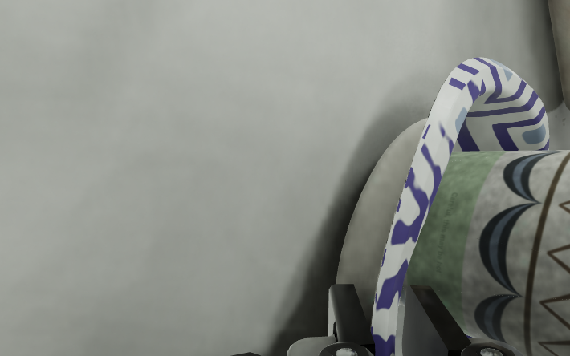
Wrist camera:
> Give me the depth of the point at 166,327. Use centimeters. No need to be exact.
13
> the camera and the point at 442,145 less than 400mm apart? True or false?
True
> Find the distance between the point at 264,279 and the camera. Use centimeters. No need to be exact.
16
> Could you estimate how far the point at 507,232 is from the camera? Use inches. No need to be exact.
6
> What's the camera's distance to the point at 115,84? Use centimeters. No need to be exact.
11
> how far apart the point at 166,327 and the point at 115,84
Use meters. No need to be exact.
0.06
